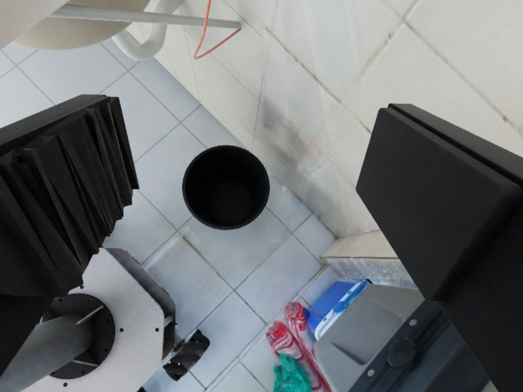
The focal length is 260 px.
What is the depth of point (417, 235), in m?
0.057
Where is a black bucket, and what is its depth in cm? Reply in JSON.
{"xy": [239, 194], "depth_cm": 123.6}
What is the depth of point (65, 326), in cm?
72.5
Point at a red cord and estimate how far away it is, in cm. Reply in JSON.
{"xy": [201, 40], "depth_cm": 44.2}
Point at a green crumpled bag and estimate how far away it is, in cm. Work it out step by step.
Pixel: (293, 385)
Edges: (273, 386), (307, 389)
Size in the image = sqrt((307 - 273)^2 + (389 - 386)^2) = 34 px
Physical size ≈ 12.8 cm
Distance from the camera = focal length * physical size / size in the image = 260 * 12.8 / 34 = 97.9 cm
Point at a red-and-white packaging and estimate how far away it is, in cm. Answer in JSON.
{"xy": [294, 350], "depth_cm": 101.9}
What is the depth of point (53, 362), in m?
0.645
